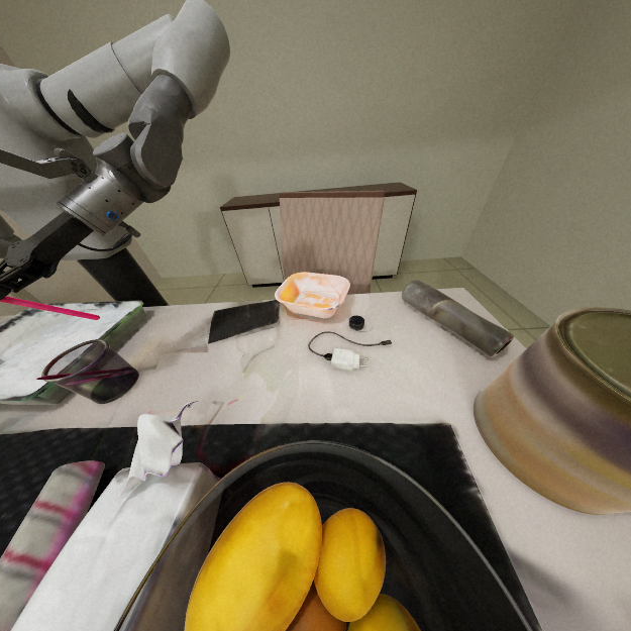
estimated depth of the spot at (x=115, y=184):
28.6cm
the grey cylinder seen at (x=445, y=316) or the large mango seen at (x=233, y=600) in front:
the large mango
the spot at (x=293, y=570) vs the pink pen seen at (x=77, y=313) farther:
the pink pen seen at (x=77, y=313)
camera range to the spot at (x=549, y=475):
22.9cm
the black sheet seen at (x=255, y=316) depth (from camera):
54.0cm
d(the pink pen seen at (x=77, y=313), the grey cylinder seen at (x=445, y=316)):
71.0cm
line length the spot at (x=115, y=184) to the large mango seen at (x=233, y=600):
49.6cm
